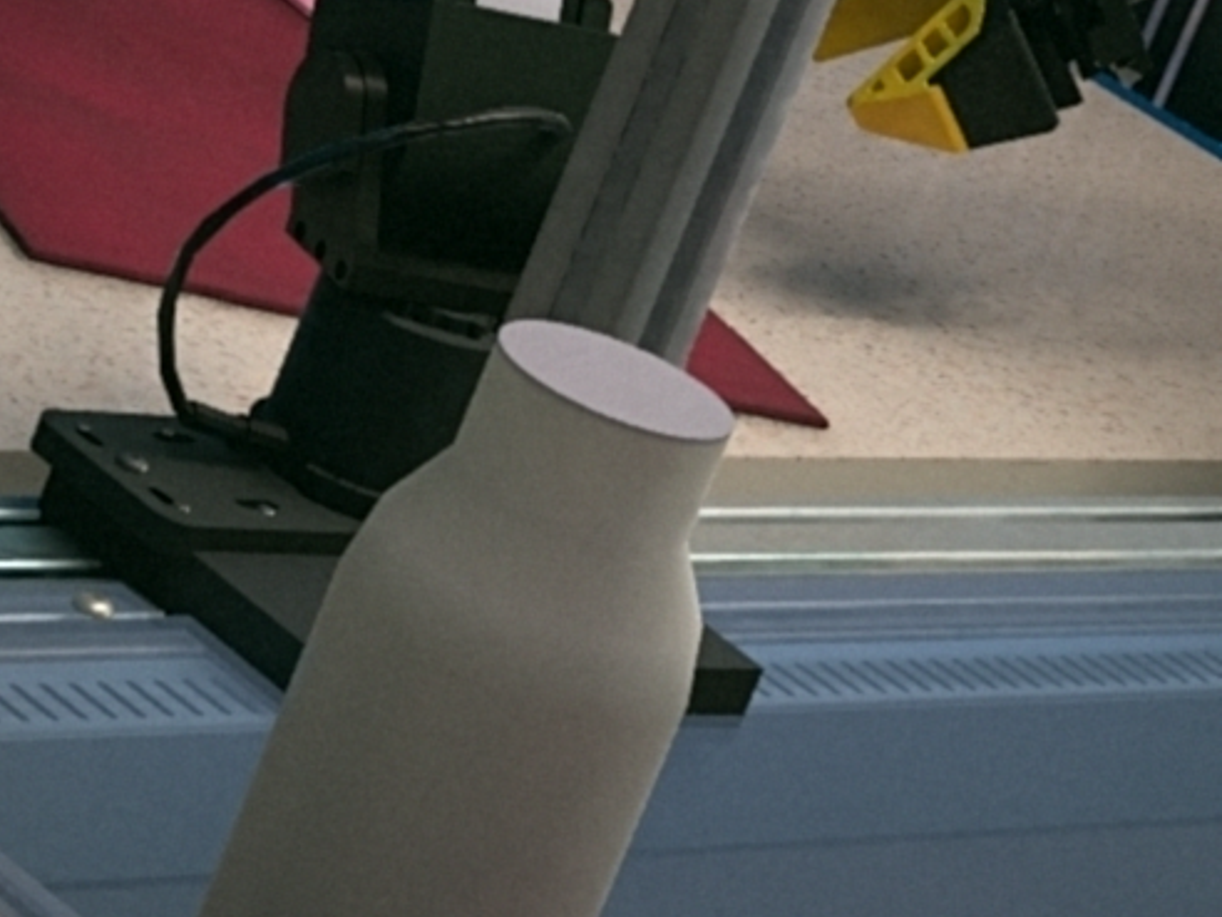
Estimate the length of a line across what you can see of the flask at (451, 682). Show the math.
Real size ≈ 7.1 cm
Endpoints: (313, 627), (660, 767)
Size in the image = √((660 − 313)² + (767 − 627)²) = 374 px
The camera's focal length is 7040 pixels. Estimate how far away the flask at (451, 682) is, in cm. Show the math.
Distance from the camera = focal length × real size ÷ size in the image = 7040 × 7.1 ÷ 374 = 133.6 cm
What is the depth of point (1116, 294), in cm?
264.6
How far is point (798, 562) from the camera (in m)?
2.232
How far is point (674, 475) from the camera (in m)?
1.319
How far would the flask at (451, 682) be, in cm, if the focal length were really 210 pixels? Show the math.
Distance from the camera = focal length × real size ÷ size in the image = 210 × 7.1 ÷ 374 = 4.0 cm
